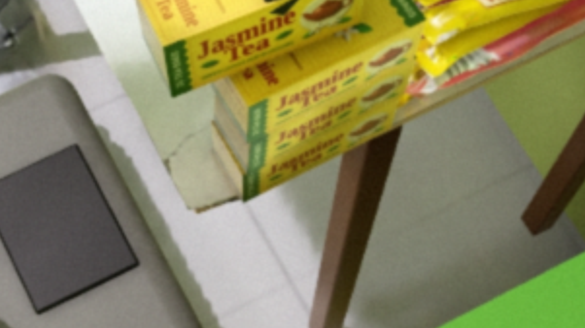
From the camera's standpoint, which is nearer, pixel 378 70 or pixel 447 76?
pixel 378 70

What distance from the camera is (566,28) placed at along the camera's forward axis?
3.192ft

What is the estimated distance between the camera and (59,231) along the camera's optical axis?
1505 millimetres

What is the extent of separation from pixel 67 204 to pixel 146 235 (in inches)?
4.52

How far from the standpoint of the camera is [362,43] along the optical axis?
2.590ft

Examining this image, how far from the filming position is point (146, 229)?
153.7 centimetres

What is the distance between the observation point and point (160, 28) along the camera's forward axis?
0.717m

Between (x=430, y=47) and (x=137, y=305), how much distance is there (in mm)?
671

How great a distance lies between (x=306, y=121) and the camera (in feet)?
2.776

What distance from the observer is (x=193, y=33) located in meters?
0.715

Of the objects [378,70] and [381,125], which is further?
[381,125]

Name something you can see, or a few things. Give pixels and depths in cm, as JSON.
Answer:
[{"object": "tea box", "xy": [228, 8], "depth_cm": 72.4}]

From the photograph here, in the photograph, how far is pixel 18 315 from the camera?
146.3cm

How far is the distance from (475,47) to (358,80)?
0.528ft

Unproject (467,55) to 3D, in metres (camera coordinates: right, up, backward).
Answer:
(0.140, 0.087, -0.954)

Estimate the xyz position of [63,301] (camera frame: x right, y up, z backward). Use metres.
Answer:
(-0.296, -0.179, -1.469)

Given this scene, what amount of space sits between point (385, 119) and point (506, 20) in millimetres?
126
